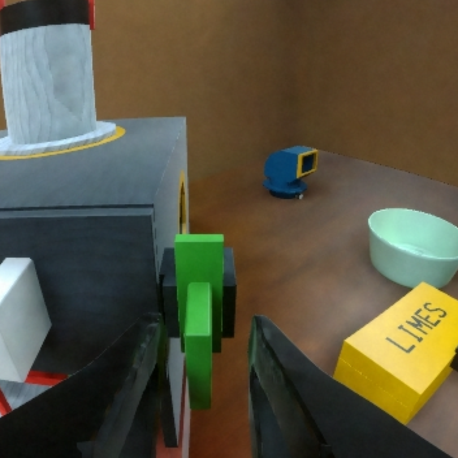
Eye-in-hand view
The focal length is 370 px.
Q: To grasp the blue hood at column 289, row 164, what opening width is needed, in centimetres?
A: About 7.2 cm across.
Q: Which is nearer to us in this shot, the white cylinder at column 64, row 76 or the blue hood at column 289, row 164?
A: Going with the white cylinder.
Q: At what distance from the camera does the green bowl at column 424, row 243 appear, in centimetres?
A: Its depth is about 39.4 cm.
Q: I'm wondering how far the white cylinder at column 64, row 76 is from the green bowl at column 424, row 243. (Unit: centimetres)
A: Around 42.0 cm, point to point.
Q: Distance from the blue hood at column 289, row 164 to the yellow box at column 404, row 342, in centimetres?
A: The distance is about 35.2 cm.
